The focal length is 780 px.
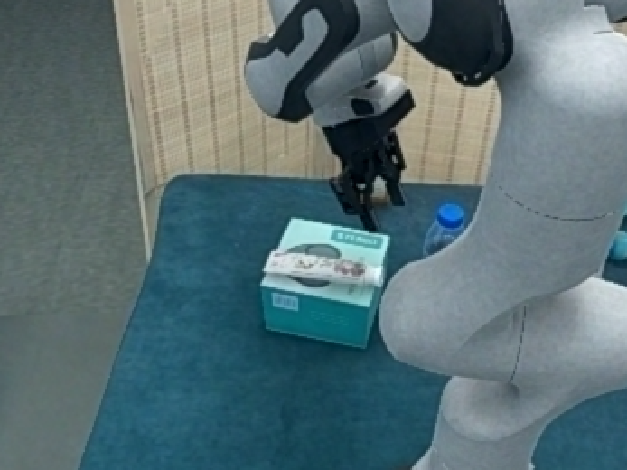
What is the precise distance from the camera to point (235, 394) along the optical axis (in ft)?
3.630

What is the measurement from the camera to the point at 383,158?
1.080m

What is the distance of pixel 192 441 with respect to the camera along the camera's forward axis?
1.045 metres

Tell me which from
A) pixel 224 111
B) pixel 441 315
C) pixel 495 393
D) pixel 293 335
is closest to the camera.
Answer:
pixel 441 315

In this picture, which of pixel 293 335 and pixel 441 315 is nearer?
pixel 441 315

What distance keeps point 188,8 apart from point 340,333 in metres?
0.653

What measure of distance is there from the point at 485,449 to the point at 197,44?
98.2cm

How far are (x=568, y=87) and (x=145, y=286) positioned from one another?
903 mm

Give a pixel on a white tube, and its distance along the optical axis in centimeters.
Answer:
(367, 275), 112.7 centimeters

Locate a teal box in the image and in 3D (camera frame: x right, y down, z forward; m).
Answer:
(282,304), at (-0.045, 0.104, 1.162)

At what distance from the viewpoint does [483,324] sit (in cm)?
65.2

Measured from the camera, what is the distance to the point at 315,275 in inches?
45.02

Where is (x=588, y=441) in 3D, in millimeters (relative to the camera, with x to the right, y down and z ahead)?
(381, 287, 1044)

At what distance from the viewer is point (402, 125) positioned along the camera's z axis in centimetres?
180.6

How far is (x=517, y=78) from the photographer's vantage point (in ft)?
1.744

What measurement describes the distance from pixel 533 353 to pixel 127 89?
97.3 cm

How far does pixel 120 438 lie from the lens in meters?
1.050

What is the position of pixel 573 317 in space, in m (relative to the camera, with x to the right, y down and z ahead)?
(0.229, 0.072, 0.673)
